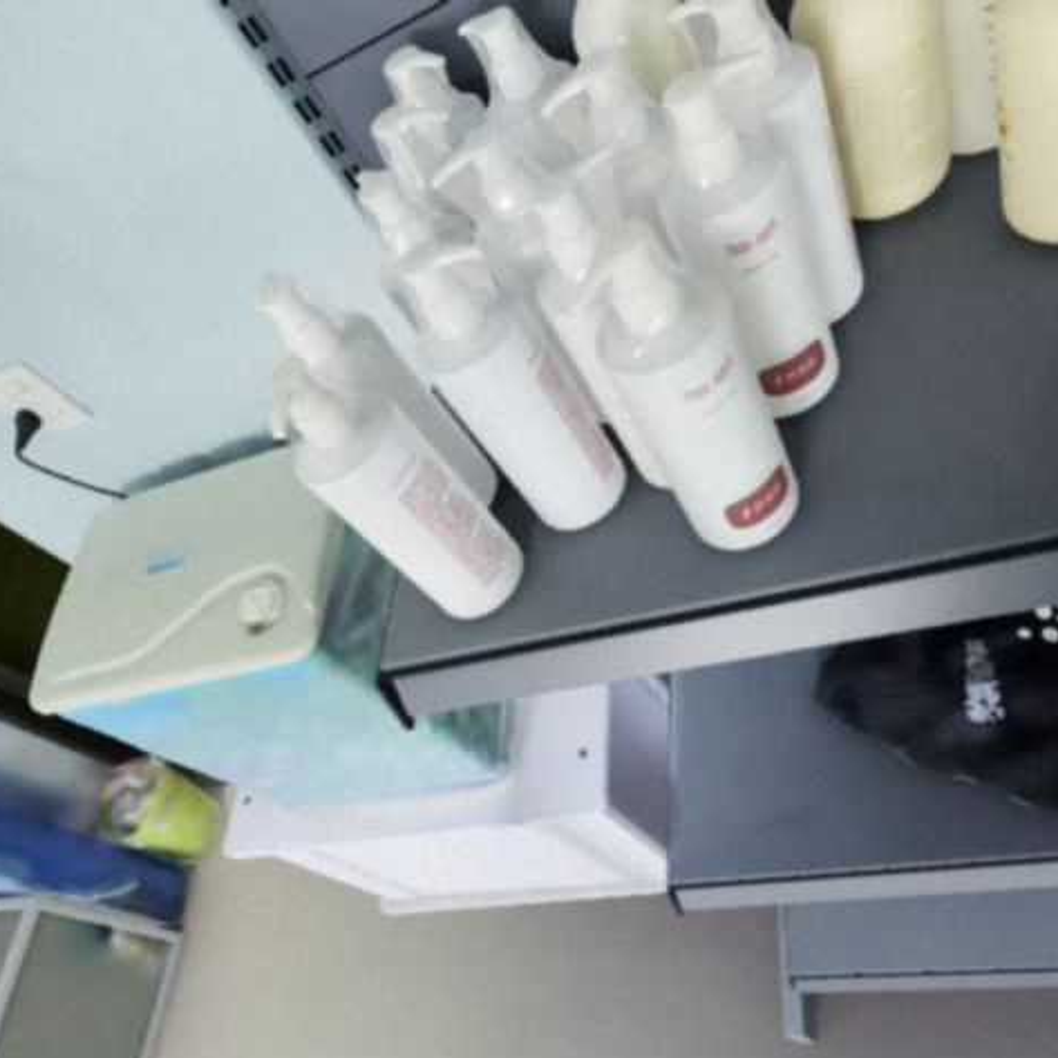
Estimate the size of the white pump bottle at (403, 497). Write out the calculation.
Physical size: about 17.5 cm
Endpoints: (273, 367), (505, 599)
Size in pixels = sqrt((505 - 273)^2 + (599 - 367)^2) = 328 px
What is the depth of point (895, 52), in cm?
44.0
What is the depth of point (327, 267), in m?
0.774
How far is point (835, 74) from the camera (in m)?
0.452
